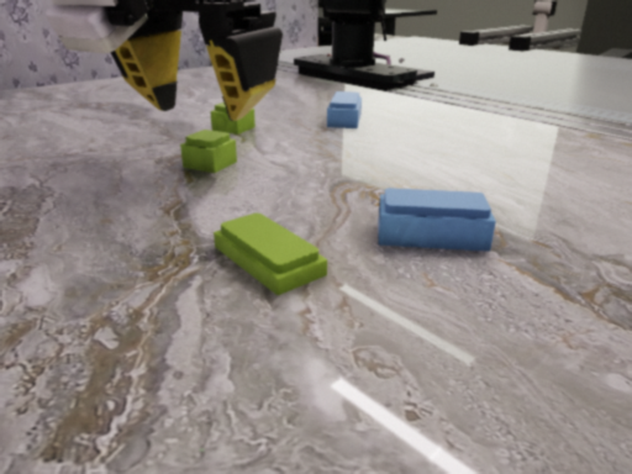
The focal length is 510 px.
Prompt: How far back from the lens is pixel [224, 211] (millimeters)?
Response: 336 mm

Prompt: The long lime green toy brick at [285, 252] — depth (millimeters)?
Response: 256 mm

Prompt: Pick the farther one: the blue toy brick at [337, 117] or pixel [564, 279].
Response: The blue toy brick at [337, 117]

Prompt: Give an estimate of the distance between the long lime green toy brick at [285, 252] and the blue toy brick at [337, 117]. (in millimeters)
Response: 293 mm

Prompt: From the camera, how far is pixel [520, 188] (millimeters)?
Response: 379 mm

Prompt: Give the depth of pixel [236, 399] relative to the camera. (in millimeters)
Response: 188 mm

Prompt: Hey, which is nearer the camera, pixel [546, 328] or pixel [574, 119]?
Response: Pixel [546, 328]

